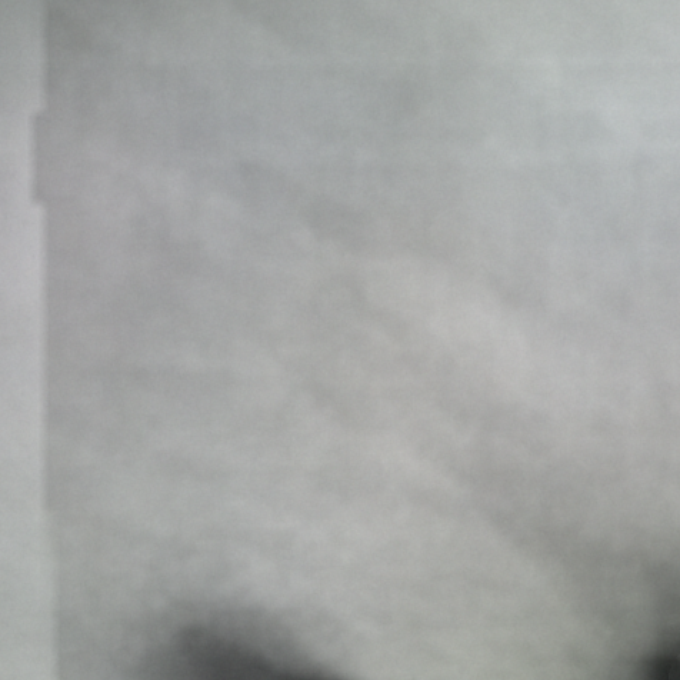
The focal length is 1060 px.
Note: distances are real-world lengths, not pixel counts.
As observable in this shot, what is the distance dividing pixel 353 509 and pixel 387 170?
0.027 m

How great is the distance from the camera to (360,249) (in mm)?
78

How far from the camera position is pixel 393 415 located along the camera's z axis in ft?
0.269

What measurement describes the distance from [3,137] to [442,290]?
0.110 feet

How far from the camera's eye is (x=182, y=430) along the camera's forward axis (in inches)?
3.27

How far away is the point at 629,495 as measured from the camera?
8.3 cm

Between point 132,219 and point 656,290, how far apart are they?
39mm

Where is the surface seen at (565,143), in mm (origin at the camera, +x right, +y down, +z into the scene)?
(16, -14, 76)

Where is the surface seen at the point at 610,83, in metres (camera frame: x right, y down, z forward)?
(0.019, -0.018, 0.074)

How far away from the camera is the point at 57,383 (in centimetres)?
8.2

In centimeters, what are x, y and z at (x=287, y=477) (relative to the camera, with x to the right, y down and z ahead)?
(-0.4, 1.1, 8.4)

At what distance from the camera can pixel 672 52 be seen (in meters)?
0.074

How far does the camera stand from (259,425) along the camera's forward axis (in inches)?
3.25

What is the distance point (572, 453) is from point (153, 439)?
0.033 meters

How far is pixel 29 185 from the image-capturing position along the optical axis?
0.078 m

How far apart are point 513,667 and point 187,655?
27 mm

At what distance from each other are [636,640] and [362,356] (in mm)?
34

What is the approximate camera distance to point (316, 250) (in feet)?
0.258
